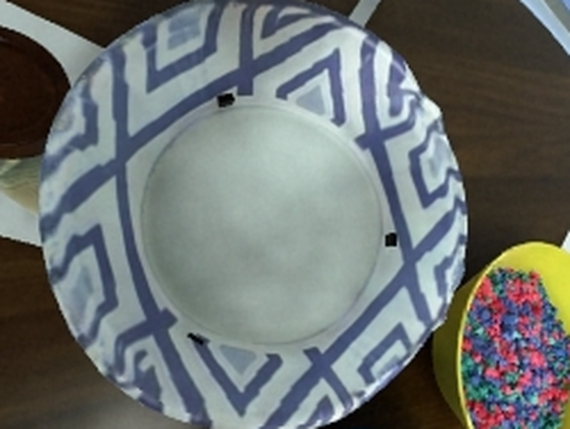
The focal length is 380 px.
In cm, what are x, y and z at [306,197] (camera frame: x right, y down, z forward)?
(1.3, -0.6, 17.6)

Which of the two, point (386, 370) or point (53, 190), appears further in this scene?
point (386, 370)

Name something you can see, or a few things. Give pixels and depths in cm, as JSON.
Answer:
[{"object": "patterned paper dish", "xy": [299, 265], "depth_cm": 17.1}]

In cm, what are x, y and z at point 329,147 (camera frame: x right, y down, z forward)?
(2.4, -3.0, 18.1)

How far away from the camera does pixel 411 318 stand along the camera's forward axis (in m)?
0.152

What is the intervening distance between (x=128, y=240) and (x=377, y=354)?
102 mm

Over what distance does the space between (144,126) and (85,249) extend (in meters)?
0.049

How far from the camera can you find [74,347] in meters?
0.233

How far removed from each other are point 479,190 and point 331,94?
24.0 centimetres

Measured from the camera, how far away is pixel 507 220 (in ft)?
1.128

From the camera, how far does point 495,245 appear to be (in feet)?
1.095

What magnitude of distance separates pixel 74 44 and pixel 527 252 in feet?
1.098

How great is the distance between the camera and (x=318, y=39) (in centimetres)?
15.4

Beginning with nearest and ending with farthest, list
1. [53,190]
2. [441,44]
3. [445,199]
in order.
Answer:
[53,190] < [445,199] < [441,44]

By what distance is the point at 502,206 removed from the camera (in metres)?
0.346

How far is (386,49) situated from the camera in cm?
15.2

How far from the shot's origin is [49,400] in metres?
0.224

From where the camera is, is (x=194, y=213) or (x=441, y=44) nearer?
(x=194, y=213)
